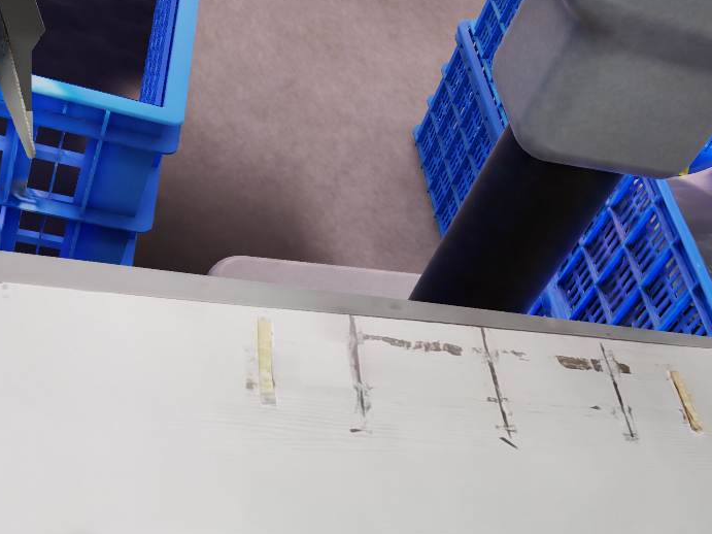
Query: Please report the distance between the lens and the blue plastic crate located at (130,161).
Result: 1118 mm
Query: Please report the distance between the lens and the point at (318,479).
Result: 629 mm
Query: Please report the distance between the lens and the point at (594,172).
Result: 900 mm
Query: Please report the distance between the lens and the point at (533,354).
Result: 769 mm
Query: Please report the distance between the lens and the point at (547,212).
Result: 940 mm
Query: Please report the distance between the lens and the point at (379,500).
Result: 633 mm
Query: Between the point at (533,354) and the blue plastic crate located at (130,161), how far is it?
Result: 565 mm
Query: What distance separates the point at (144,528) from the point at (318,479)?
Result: 114 mm
